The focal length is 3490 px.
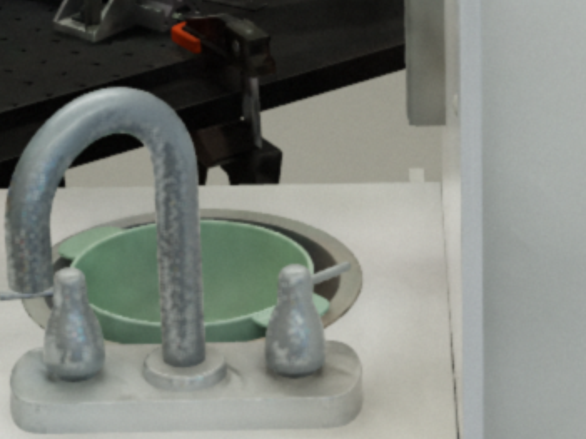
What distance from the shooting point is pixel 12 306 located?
1667 mm

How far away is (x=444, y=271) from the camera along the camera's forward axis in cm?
169.0

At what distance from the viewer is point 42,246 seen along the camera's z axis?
147.5 cm

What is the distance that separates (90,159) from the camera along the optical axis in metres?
2.197

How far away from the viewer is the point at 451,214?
161.0 cm

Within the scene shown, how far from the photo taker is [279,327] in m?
1.551

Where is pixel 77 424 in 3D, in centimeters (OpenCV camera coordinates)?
(-9.5, 9.1, 155.0)

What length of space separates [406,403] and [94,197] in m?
0.272

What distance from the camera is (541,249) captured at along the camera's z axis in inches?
57.95

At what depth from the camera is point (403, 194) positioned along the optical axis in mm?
1771

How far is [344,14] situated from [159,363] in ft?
2.715

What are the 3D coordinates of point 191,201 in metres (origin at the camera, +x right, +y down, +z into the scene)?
(-0.044, -0.008, 1.526)
